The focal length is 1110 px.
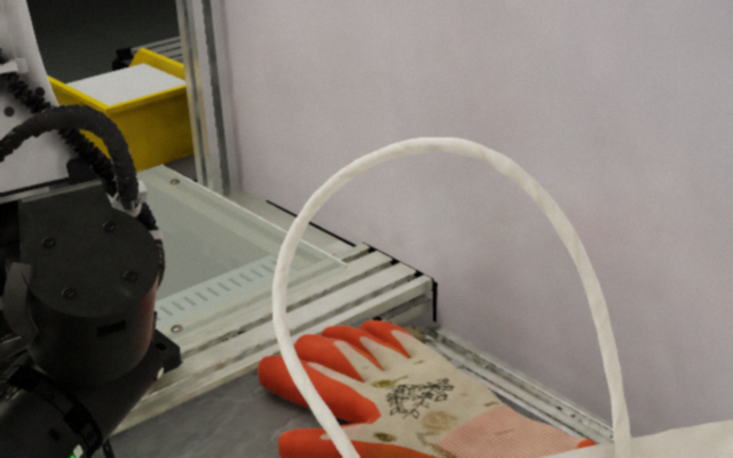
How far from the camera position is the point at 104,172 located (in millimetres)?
557

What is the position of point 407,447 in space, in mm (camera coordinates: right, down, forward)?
(25, 133, 677)

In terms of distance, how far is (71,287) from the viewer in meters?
0.451

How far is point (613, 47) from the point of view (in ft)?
2.230

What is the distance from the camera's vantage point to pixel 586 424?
0.803 meters

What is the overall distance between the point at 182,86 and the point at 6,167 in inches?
23.34

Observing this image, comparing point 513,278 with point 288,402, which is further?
point 513,278

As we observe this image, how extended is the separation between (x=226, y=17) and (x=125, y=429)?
43.7cm

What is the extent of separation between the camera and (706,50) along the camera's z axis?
627 mm

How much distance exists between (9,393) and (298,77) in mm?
521

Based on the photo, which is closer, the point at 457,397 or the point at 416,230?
the point at 457,397

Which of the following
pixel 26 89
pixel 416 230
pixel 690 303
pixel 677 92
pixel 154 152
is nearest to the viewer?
pixel 26 89

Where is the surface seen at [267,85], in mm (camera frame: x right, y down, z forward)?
(-90, -131, 1005)

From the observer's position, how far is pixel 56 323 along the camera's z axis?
45.2 cm

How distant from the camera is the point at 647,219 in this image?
702 mm

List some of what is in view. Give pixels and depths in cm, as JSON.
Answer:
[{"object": "paper bag", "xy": [717, 434], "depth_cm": 28.2}]

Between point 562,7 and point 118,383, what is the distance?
1.214 feet

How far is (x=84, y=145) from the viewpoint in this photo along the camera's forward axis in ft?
1.789
